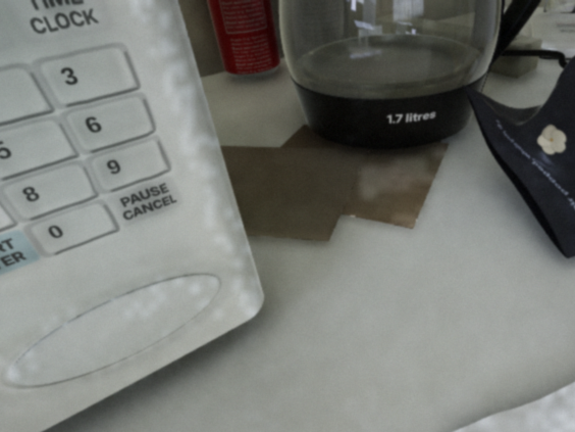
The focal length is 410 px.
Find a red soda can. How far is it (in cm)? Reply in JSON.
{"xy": [242, 21], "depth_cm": 41.8}
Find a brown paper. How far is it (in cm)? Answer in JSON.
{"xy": [385, 184], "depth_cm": 27.2}
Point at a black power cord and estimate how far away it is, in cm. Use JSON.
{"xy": [516, 52], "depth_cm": 38.0}
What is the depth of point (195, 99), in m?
0.116
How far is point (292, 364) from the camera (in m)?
0.174
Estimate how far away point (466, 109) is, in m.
0.306
